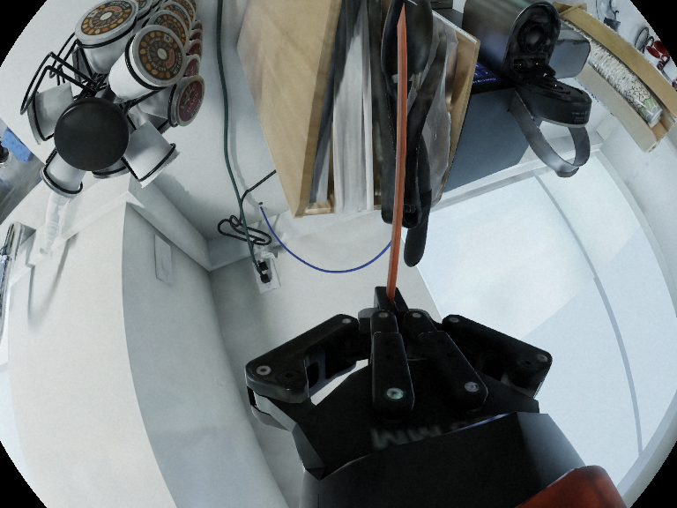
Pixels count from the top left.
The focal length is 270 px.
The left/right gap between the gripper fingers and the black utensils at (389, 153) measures 0.9 centimetres to the right.
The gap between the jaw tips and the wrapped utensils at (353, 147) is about 11.7 centimetres.
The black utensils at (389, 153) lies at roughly 19.8 centimetres from the camera.
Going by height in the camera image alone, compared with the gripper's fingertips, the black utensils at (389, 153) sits higher.
